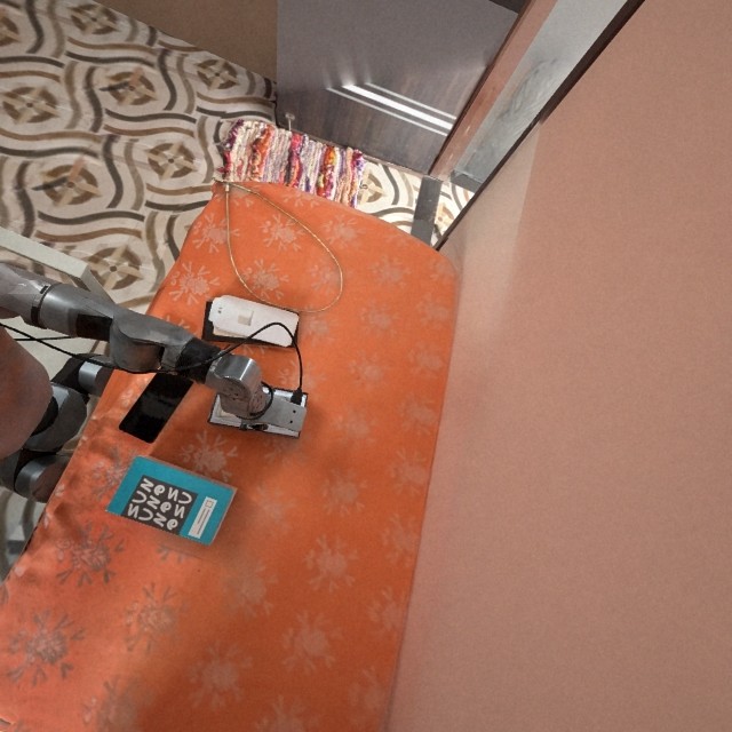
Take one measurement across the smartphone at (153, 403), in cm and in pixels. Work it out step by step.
True size ≈ 7.3 cm
Edge pixels: (140, 395), (171, 415)
Size in pixels = √((171 - 140)² + (415 - 395)²) = 37 px
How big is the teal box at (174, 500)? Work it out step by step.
True size ≈ 18.8 cm
Edge pixels: (122, 481), (224, 518)
Size in pixels = √((224 - 122)² + (518 - 481)²) = 109 px
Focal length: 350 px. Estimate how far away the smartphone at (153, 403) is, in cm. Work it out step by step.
Depth = focal length · true size / size in pixels = 350 · 7.3 / 37 = 69.1 cm
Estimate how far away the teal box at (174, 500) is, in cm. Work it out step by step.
Depth = focal length · true size / size in pixels = 350 · 18.8 / 109 = 60.4 cm
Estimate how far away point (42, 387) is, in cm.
58.7
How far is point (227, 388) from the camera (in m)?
0.498
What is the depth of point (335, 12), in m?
1.369
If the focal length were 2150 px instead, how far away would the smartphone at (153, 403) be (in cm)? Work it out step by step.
Depth = focal length · true size / size in pixels = 2150 · 7.3 / 37 = 424.2 cm
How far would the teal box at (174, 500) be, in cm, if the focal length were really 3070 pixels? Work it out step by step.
Depth = focal length · true size / size in pixels = 3070 · 18.8 / 109 = 529.5 cm
